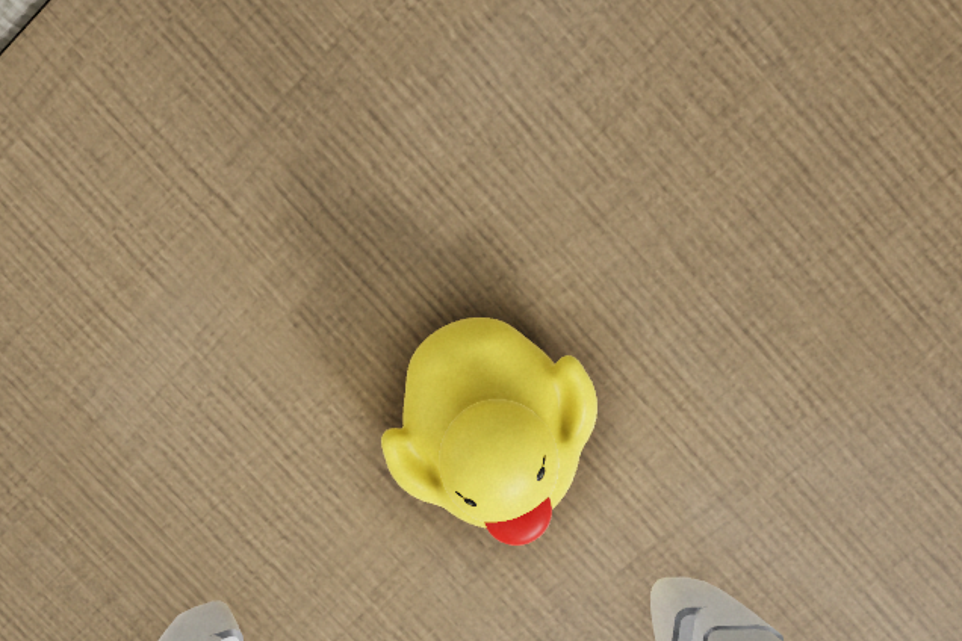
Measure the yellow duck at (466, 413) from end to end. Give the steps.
Actual size ≈ 2.9 cm
Opposite edges: (405, 383), (576, 469)
Size in pixels = sqrt((576 - 405)^2 + (469 - 383)^2) = 191 px
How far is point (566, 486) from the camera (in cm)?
13.0
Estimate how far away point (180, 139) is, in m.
0.137
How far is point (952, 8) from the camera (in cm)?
12.7
